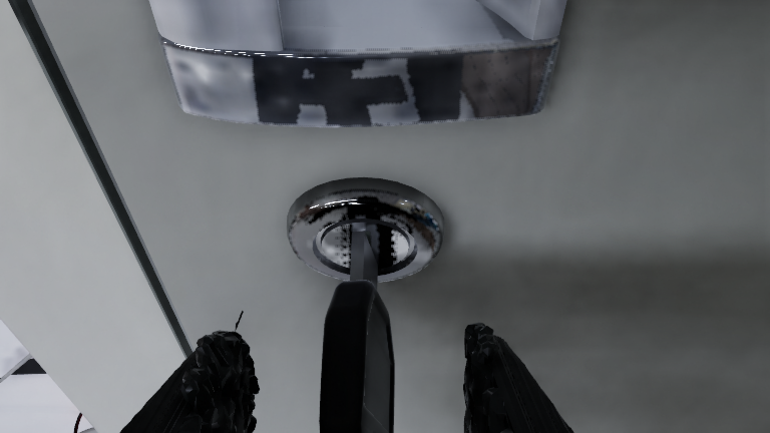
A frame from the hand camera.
> Which way, and how far, should the hand shift sideways to be centered on the surface at x=732, y=247?
A: right by 0.055 m
B: left by 0.055 m
A: right by 0.055 m
> Which way, and how far, should the hand shift sideways to be centered on the surface at x=530, y=102?
A: right by 0.020 m
B: left by 0.020 m
A: right by 0.020 m
> Which way, and how far, should the hand shift sideways to be centered on the surface at x=454, y=263?
Right by 0.014 m.
> Determine if the end effector, advanced 0.009 m along its pointing direction, would still be short of the surface at x=454, y=263.
A: No
B: Yes
B: Yes
